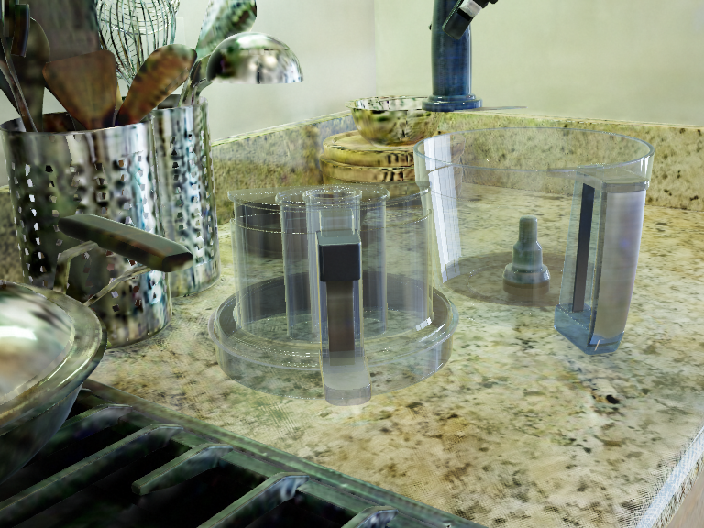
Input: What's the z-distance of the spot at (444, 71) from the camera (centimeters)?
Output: 89.1 cm.
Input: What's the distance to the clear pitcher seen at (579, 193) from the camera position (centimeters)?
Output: 66.2 cm.
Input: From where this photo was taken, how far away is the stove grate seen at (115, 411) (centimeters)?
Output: 55.1 cm.
